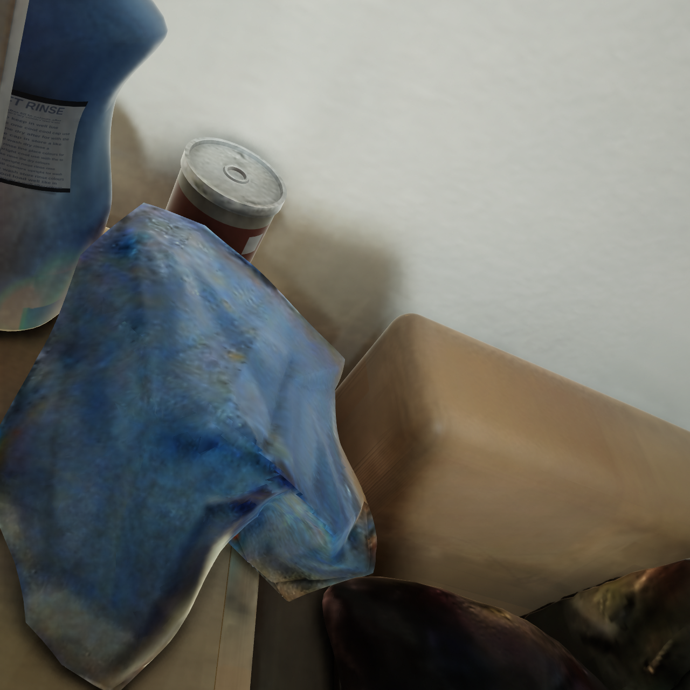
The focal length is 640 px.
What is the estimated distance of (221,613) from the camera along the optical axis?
392mm

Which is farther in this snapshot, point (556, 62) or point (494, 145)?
point (494, 145)

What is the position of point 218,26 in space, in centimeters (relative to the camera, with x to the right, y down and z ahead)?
(-9.6, -24.1, 48.7)

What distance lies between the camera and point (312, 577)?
1.299 feet

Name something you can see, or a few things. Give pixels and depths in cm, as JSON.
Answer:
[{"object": "blue plastic bag", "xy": [134, 441], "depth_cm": 32.9}]

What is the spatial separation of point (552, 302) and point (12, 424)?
1.693 feet

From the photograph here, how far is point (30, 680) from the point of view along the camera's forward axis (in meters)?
0.322

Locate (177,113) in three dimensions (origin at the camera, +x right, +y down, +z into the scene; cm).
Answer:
(-13.9, -19.1, 53.1)

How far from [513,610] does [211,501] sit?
495mm

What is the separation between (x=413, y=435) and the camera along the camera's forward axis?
514 mm

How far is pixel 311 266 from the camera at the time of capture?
633 mm

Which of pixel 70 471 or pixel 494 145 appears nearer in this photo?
pixel 70 471

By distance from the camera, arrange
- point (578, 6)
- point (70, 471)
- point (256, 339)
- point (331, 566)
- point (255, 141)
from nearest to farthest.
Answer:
point (70, 471)
point (331, 566)
point (256, 339)
point (578, 6)
point (255, 141)

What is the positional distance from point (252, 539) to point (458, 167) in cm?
35.5

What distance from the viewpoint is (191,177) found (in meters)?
0.482

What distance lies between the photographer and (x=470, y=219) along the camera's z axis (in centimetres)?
59.9

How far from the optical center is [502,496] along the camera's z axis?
54.8 centimetres

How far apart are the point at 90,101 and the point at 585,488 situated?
0.471 m
